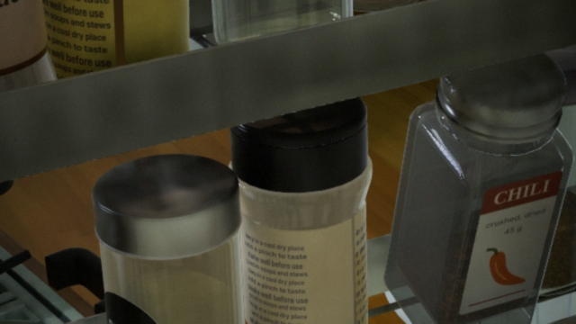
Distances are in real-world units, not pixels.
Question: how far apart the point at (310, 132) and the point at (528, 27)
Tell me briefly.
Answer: Just about 7.6 centimetres.

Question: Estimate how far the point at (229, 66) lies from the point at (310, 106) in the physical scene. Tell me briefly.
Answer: About 3.0 centimetres apart.

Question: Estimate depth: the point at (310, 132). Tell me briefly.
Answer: That's 43.0 centimetres.

